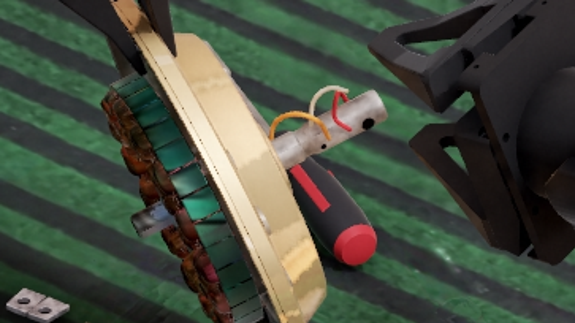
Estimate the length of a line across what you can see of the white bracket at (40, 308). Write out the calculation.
True span ≈ 2.7 cm
Endpoints: (12, 298), (59, 315)
Span in pixels = √((59 - 12)² + (315 - 298)²) = 50 px
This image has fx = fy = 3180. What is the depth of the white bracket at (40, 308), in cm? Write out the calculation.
Depth = focal length × true span / span in pixels = 3180 × 2.7 / 50 = 171.7 cm
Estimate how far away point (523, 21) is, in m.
1.339
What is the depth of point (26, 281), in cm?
163.9
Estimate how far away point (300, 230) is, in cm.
138.4
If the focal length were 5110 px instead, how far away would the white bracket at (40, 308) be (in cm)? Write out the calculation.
Depth = focal length × true span / span in pixels = 5110 × 2.7 / 50 = 275.9 cm
